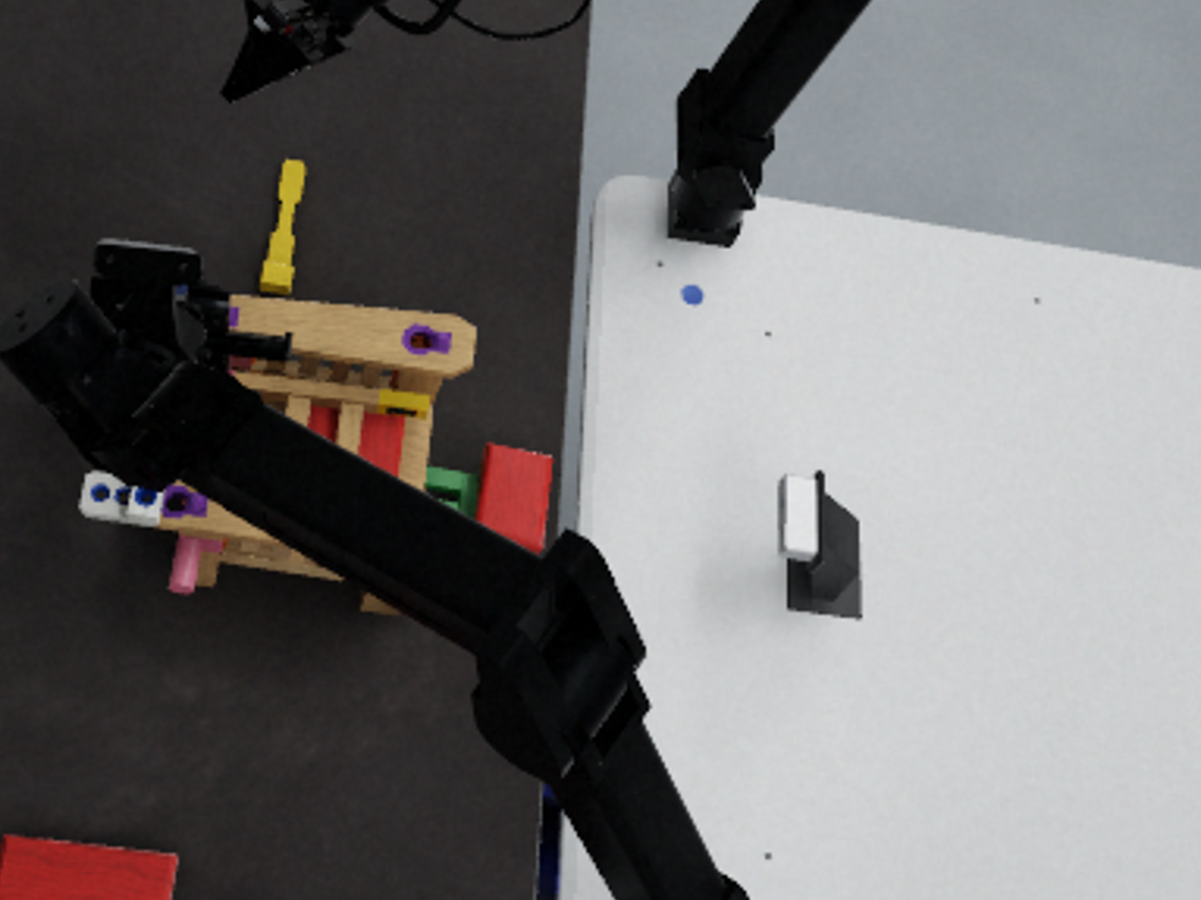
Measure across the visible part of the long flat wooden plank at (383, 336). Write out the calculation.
Real span ≈ 16.8 cm
Opposite edges: (235, 315), (472, 349)
Span in pixels = √((472 - 235)² + (349 - 315)²) = 239 px
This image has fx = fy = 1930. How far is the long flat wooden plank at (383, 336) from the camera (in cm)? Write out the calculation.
Distance = focal length · real span / span in pixels = 1930 · 16.8 / 239 = 135.7 cm
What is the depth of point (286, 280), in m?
1.494
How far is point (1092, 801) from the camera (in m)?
1.426
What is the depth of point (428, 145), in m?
1.588
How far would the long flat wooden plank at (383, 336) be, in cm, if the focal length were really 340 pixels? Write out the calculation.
Distance = focal length · real span / span in pixels = 340 · 16.8 / 239 = 23.9 cm
